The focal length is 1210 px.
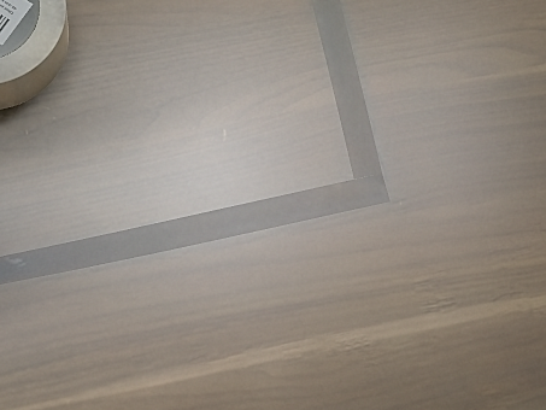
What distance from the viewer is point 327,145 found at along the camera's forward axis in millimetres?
887

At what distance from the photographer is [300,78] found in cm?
89.9

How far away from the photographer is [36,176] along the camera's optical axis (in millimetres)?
853

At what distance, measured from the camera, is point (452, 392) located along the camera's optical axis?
846mm

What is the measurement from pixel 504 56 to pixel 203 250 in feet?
0.89

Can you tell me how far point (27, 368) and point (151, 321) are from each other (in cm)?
9.1

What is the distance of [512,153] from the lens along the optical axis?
90.2 cm

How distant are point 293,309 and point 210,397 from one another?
85 millimetres

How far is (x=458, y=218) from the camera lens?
88.3 centimetres

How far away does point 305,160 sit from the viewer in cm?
88.1

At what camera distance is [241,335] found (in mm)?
839

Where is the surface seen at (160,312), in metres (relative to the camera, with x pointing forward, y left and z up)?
(0.836, 0.078, -0.075)

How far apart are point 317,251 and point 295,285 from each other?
0.03 metres

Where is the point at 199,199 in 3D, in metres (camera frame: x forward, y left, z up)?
(0.863, 0.052, 0.004)

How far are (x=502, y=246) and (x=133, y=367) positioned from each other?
27.6cm

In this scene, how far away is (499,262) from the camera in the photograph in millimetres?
878

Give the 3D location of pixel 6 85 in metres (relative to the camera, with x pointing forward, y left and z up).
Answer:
(0.825, 0.183, 0.083)
